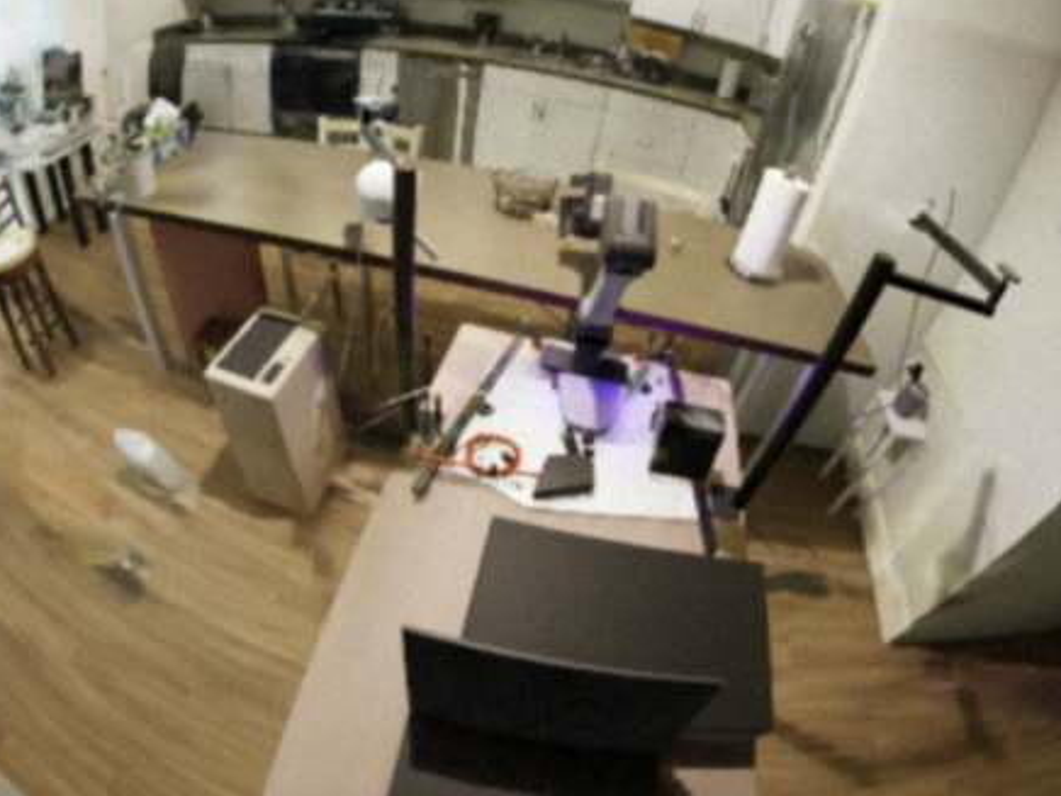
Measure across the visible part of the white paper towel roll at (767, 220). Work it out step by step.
Real size ≈ 13.4 cm
Opposite edges: (749, 214), (794, 231)
Size in the image = √((794 − 749)² + (231 − 214)²) = 48 px
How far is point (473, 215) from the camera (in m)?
1.48
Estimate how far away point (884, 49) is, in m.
1.30
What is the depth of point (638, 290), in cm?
133.5
